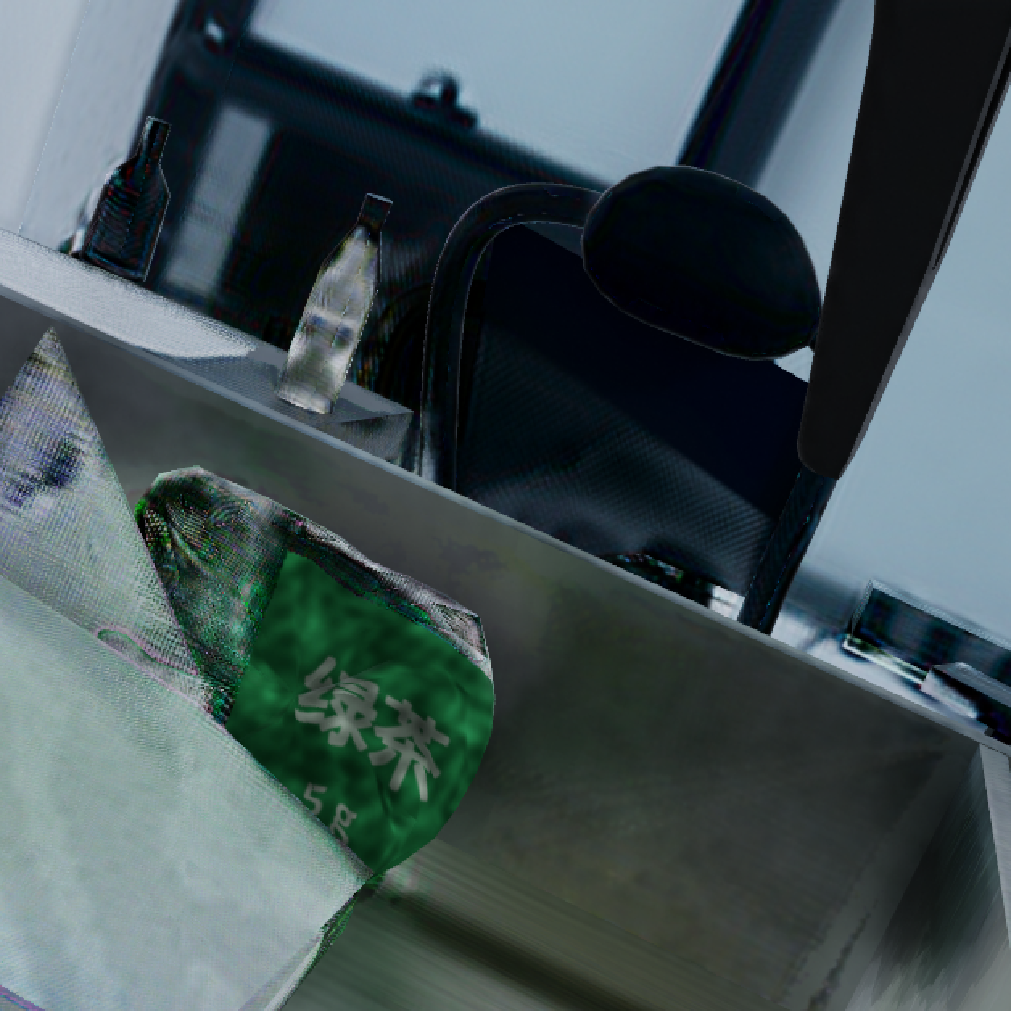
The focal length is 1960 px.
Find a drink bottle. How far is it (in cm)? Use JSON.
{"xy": [343, 297], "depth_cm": 188.6}
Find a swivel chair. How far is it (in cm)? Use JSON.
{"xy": [656, 374], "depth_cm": 206.3}
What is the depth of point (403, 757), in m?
0.406
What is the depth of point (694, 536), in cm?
207.8
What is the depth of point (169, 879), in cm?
35.4
